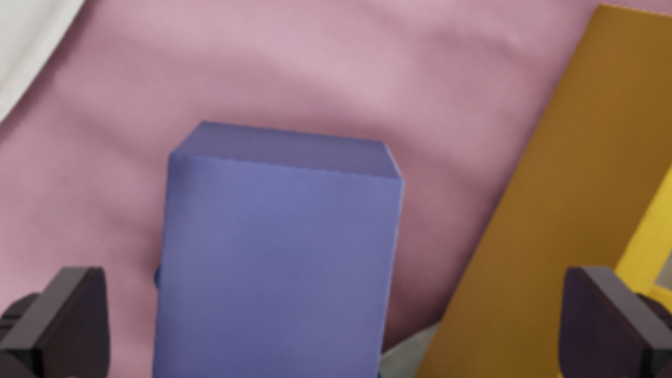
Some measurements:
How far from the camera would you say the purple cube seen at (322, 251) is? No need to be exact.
Around 24cm.
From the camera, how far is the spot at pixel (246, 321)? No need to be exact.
Somewhere near 24cm.
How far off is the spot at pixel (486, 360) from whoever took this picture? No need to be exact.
The spot at pixel (486, 360) sits about 27cm away.
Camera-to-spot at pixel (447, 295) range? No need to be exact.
It's about 32cm away.
